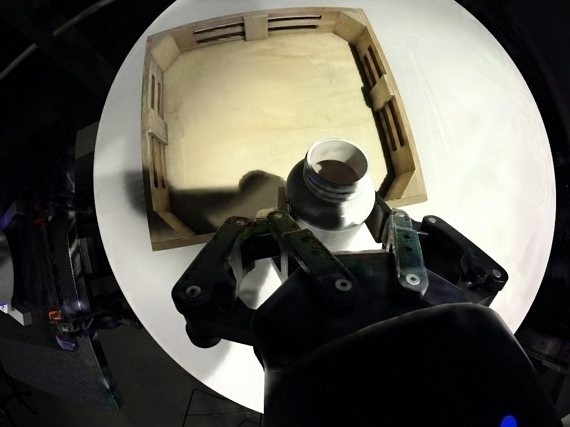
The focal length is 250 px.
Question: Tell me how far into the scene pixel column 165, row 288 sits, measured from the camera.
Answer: Approximately 10.8 in

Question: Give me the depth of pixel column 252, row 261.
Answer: Approximately 4.9 in

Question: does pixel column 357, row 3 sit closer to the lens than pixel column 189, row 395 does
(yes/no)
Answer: Yes

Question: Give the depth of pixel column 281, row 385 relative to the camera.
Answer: Approximately 1.8 in

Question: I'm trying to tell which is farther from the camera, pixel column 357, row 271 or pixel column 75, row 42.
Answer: Pixel column 75, row 42

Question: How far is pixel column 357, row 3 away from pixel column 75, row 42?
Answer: Approximately 43.4 in

